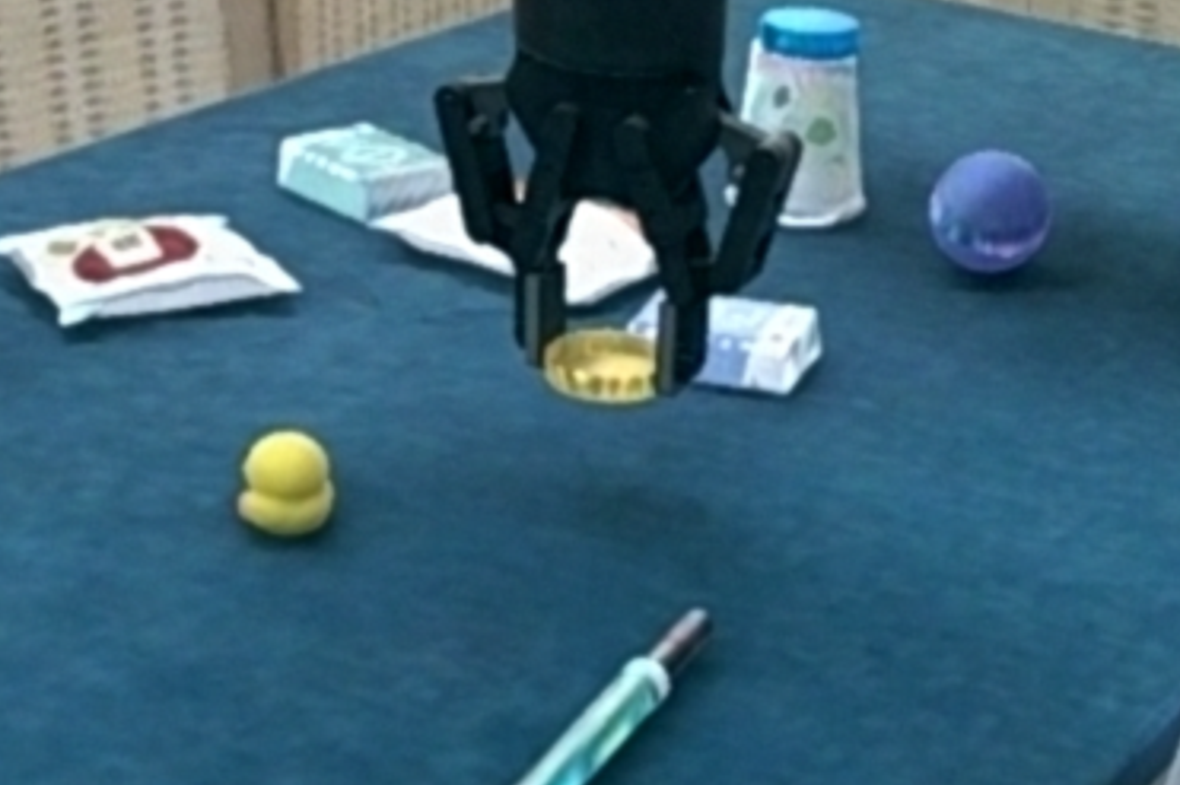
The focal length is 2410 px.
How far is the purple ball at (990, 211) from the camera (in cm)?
114.5
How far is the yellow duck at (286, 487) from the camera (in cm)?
86.8
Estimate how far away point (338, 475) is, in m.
0.93
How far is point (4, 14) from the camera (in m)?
1.69
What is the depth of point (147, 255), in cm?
104.7
